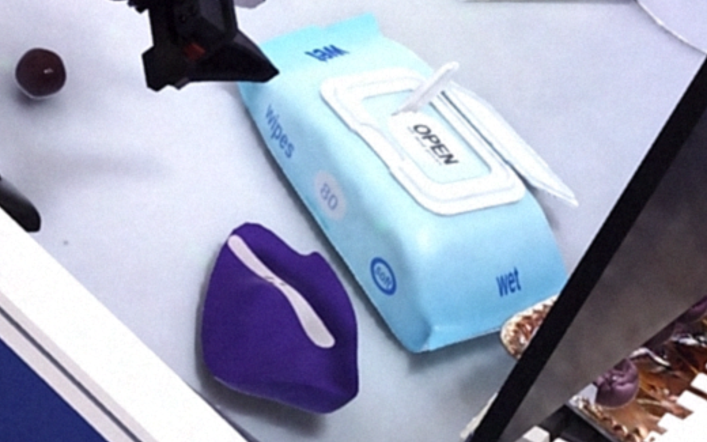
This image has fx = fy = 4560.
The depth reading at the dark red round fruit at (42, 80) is 2.51 m.
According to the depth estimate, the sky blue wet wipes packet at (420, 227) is 2.47 m from the camera.
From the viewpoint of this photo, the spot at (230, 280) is 2.46 m away.
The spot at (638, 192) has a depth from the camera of 2.08 m.
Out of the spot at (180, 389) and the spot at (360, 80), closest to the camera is the spot at (180, 389).
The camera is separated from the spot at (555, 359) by 2.18 m.
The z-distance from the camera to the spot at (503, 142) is 2.57 m.
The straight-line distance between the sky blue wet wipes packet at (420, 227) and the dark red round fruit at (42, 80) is 0.22 m.
